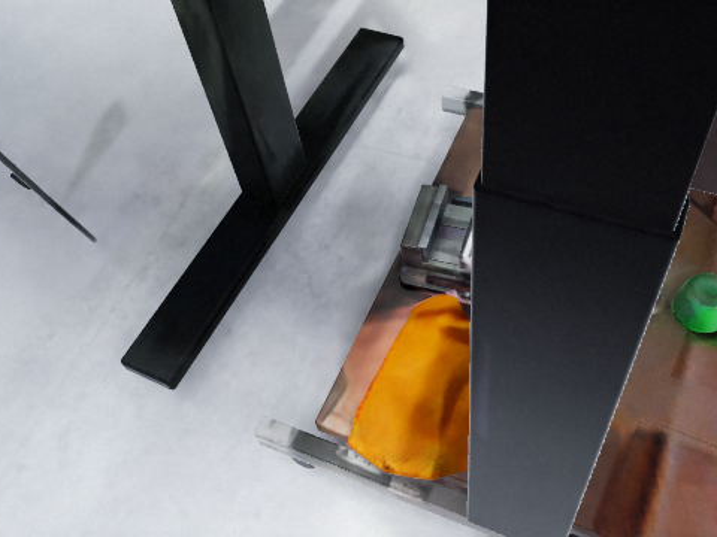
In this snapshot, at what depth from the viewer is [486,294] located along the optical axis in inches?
15.97

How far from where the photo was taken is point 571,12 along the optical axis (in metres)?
0.256

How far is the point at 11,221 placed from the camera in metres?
1.078

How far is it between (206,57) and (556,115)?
22.61 inches

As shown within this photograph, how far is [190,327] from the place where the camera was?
0.894 metres

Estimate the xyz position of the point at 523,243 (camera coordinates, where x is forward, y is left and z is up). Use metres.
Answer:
(0.359, -0.074, 0.011)

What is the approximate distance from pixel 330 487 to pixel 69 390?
335 mm

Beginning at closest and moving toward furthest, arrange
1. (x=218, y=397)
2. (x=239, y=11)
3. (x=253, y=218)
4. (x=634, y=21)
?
(x=634, y=21) < (x=239, y=11) < (x=218, y=397) < (x=253, y=218)

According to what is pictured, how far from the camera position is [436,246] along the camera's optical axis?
34.42 inches

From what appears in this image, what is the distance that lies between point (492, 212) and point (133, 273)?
740mm

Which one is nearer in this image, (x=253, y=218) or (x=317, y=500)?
(x=317, y=500)

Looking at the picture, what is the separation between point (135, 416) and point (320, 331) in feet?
0.758

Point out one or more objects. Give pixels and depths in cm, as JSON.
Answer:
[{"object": "green cylinder", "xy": [702, 308], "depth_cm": 79.0}]

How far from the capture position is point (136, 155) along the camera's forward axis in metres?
1.123

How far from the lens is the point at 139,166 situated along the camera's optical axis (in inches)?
43.71

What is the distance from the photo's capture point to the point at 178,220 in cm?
104.7

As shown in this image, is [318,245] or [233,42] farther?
[318,245]

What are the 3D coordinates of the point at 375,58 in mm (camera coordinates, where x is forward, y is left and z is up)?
(1117, -24, 295)
